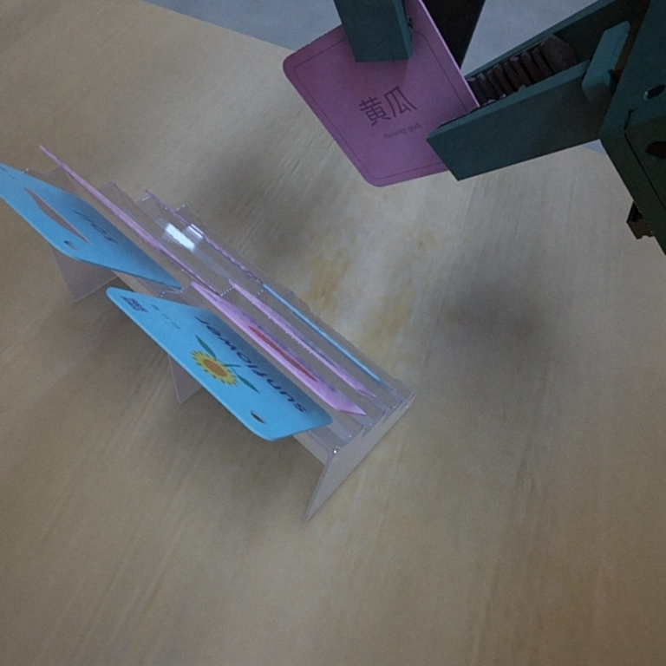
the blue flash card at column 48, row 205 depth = 227 millimetres
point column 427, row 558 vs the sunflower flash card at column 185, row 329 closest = the sunflower flash card at column 185, row 329
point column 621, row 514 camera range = 318 millimetres
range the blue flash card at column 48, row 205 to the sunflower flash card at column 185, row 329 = 85 millimetres
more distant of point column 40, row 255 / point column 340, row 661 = point column 40, row 255
